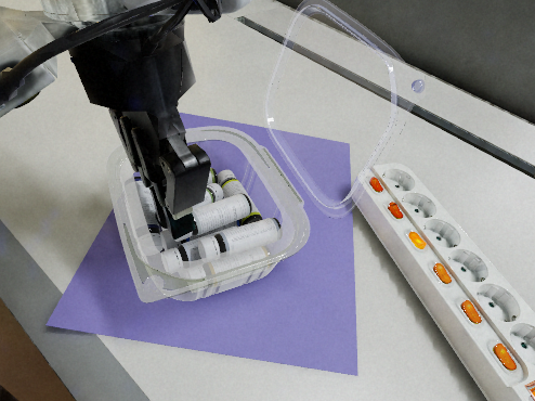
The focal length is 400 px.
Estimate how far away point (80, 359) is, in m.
0.313
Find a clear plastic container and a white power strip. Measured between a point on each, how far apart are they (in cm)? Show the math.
Clear plastic container: pixel (341, 98), depth ≈ 34.1 cm
White power strip: pixel (525, 356), depth ≈ 34.6 cm
Difference in the image plane ≈ 27.7 cm
Depth difference = 34.6 - 34.1 = 0.5 cm
Straight-line distance = sqrt(difference in the image plane^2 + depth difference^2) = sqrt(27.7^2 + 0.5^2) = 27.7 cm
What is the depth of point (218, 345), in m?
0.330
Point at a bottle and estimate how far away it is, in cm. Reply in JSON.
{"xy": [238, 210], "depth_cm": 38.2}
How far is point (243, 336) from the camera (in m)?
0.339
